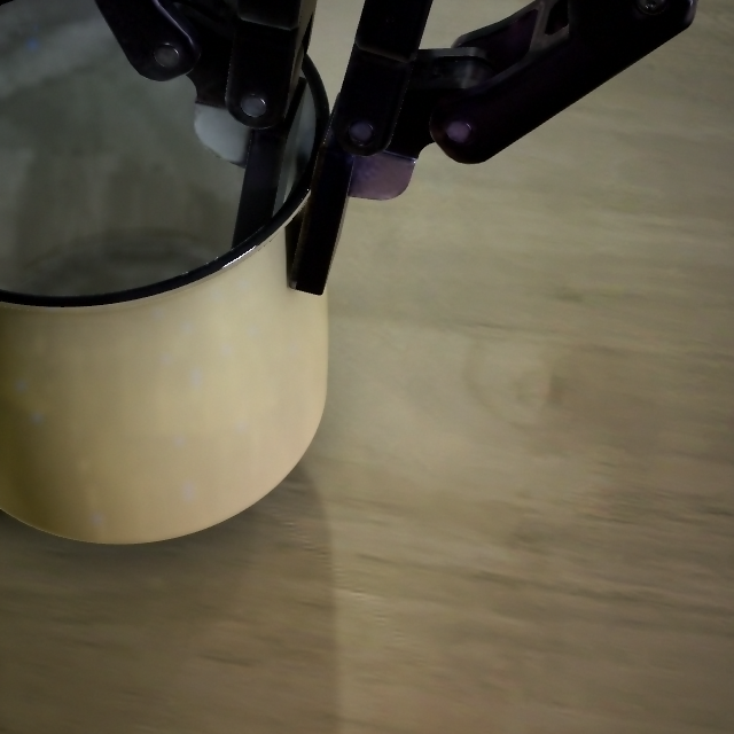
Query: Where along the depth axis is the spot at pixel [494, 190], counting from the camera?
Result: 0.693 meters
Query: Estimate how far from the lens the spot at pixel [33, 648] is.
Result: 0.599 meters
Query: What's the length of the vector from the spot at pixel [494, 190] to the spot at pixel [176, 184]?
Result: 0.096 meters
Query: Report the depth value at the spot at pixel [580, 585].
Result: 0.609 meters
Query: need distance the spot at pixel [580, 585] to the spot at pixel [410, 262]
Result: 0.105 meters
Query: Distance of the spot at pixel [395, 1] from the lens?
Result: 0.512 meters
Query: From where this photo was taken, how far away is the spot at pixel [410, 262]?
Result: 0.676 meters
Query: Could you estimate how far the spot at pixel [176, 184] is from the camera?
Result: 0.631 meters
